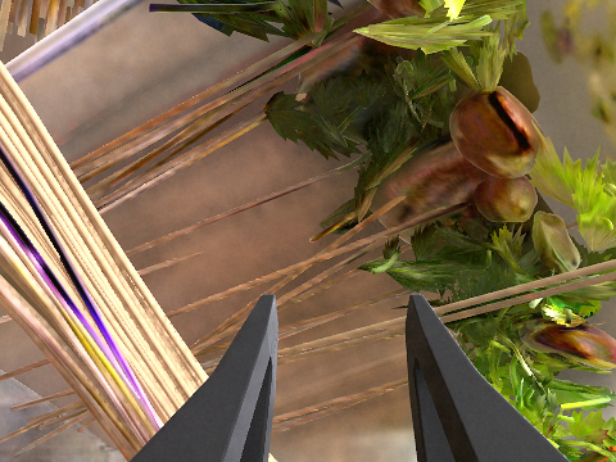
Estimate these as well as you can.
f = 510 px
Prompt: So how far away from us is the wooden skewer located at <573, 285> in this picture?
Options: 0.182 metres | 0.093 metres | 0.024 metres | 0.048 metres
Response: 0.182 metres

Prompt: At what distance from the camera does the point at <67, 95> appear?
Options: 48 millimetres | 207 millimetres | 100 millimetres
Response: 207 millimetres

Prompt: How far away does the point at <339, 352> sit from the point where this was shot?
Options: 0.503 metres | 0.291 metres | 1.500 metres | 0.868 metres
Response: 0.291 metres

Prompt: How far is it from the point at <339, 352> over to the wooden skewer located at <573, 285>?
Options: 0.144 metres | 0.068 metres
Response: 0.144 metres

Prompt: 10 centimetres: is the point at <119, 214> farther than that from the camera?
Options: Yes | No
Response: Yes

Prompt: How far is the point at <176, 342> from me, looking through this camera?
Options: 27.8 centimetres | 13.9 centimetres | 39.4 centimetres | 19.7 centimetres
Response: 19.7 centimetres

